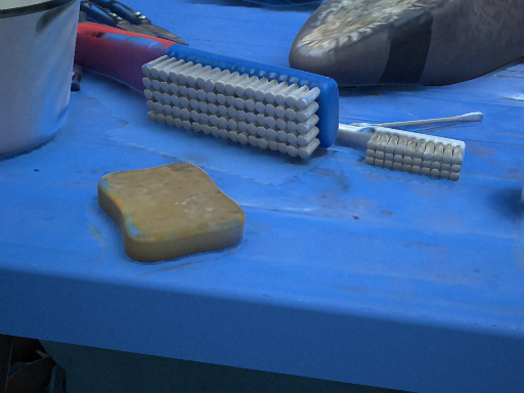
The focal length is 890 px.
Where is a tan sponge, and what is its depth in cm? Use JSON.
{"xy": [150, 210], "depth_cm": 29.6}
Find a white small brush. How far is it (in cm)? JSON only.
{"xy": [449, 159], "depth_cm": 35.2}
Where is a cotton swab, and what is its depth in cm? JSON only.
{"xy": [470, 118], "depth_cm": 41.7}
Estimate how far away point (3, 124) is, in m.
0.337
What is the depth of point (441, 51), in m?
0.444
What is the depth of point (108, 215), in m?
0.307
